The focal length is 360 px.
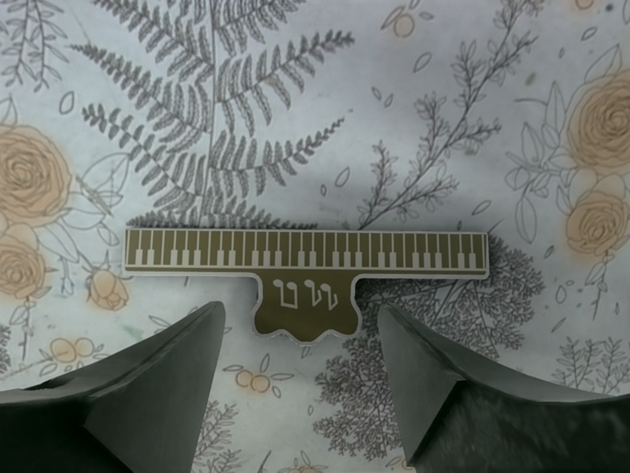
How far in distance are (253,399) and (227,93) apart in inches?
5.47

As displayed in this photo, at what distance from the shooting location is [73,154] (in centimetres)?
14.1

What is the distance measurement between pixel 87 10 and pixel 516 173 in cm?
17.4

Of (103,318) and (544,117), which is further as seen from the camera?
(103,318)

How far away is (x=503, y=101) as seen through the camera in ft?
0.452

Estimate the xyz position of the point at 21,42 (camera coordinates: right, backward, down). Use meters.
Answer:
(-0.107, -0.130, -0.071)

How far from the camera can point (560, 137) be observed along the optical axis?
0.465 feet

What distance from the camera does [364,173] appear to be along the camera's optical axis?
0.144 m

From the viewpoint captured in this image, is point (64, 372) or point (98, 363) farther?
point (64, 372)

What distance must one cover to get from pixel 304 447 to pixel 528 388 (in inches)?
5.80

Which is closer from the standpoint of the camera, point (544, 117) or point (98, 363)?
point (98, 363)

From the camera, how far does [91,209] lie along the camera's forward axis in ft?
0.482

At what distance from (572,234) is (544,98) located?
59mm

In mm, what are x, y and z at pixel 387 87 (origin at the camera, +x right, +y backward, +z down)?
(28, -136, -57)

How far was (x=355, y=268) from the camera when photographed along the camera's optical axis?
14.3 centimetres

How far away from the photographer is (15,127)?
138 mm

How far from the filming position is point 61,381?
7.2 cm
